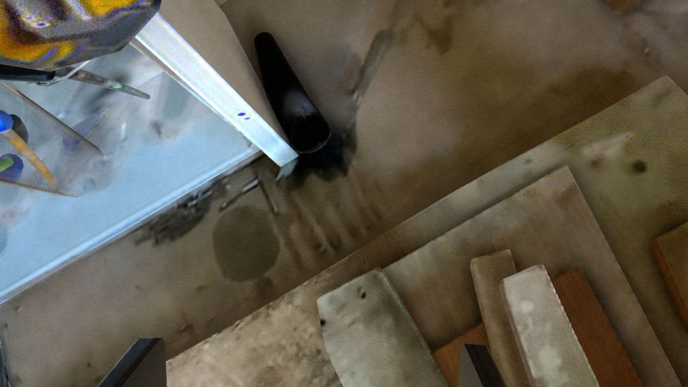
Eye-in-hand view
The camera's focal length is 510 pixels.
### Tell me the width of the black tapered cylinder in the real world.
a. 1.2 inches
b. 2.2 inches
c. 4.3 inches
a. 1.2 inches

